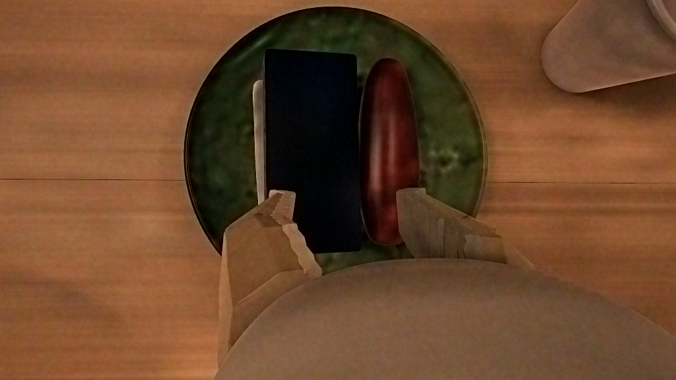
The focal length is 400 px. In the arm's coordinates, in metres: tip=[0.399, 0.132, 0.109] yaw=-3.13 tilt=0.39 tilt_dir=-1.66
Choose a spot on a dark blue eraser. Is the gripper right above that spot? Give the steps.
Dark blue eraser: pixel (318, 173)
Where the gripper would land: (344, 209)
Gap right in the picture: about -0.017 m
Gap up in the picture: about 0.022 m
Picture right, in the arm's axes = (cos(yaw), sin(yaw)) = (cos(-3.13), sin(-3.13)) = (-1.000, -0.012)
Picture up, in the arm's axes = (-sin(yaw), cos(yaw)) = (0.012, -1.000)
Move = gap right * picture right + gap up * picture up = -0.017 * (-1.000, -0.012) + 0.022 * (0.012, -1.000) = (0.017, -0.022) m
New position = tip + move = (0.399, 0.132) + (0.017, -0.022) = (0.416, 0.110) m
Length of the move = sqrt(0.017^2 + (-0.022)^2) = 0.028 m
Lined up (within 0.02 m)? 0.028 >= 0.02, so no
